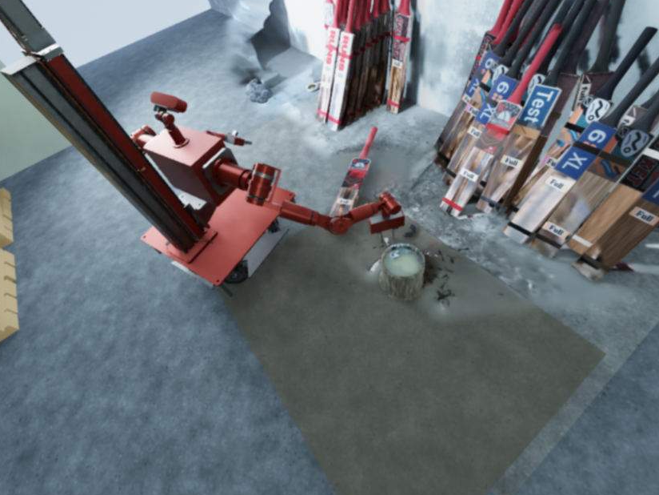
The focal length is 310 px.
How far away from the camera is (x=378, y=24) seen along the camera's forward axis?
6.025 ft

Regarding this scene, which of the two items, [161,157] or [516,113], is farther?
[516,113]

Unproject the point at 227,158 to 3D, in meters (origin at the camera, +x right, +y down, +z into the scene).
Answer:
(-0.393, -0.345, 1.190)

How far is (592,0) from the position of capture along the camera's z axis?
3.625 ft

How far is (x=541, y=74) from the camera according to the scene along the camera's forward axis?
51.88 inches

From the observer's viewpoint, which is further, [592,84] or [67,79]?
[592,84]

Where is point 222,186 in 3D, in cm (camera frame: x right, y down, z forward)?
(-42.1, -24.3, 122.2)

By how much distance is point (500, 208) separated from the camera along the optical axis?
1.55 metres

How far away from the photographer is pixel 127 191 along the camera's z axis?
1.08 meters

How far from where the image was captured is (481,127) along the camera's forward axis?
1515mm

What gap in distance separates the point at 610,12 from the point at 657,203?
0.71 m

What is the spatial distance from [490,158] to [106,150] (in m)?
1.52

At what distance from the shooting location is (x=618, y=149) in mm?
1156

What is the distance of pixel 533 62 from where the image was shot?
1.27 metres

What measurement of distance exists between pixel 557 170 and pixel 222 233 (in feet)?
4.88

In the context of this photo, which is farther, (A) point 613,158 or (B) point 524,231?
(B) point 524,231

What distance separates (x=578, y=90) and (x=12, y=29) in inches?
72.89
